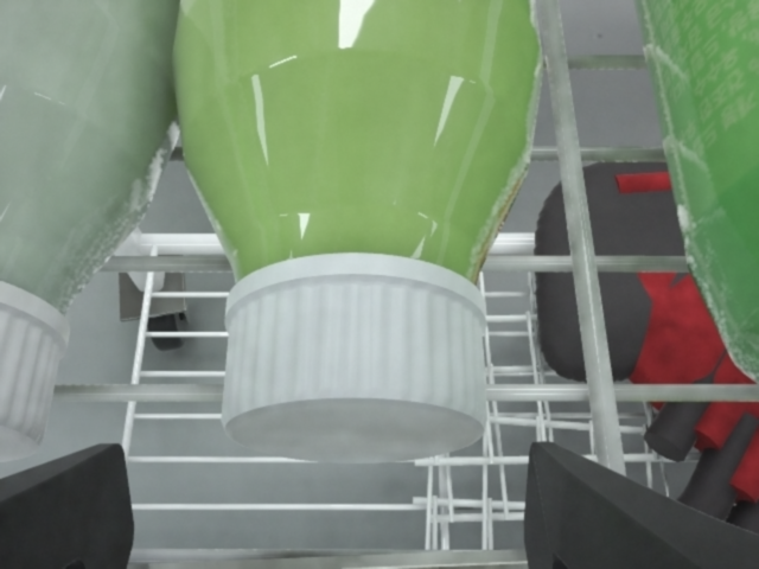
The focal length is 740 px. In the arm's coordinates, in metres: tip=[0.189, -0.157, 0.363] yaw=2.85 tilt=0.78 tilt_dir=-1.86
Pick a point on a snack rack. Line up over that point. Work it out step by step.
Snack rack: pixel (607, 419)
Where the gripper would land: below the image
Gap right in the image ~ 0.042 m
Gap up in the image ~ 0.014 m
Image right, in the arm's axes = (cos(yaw), sin(yaw)) = (cos(2.85), sin(2.85)) = (-0.958, 0.287)
Image up, in the arm's axes = (-sin(yaw), cos(yaw)) = (-0.287, -0.958)
Move = gap right * image right + gap up * image up = 0.042 * (-0.958, 0.287) + 0.014 * (-0.287, -0.958) = (-0.044, -0.001) m
Target = tip + move = (0.189, -0.157) + (-0.044, -0.001) = (0.145, -0.158) m
Distance to move = sqrt((-0.044)**2 + (-0.001)**2) = 0.044 m
Lined up before the move (within 0.02 m)? 0.044 >= 0.02, so no
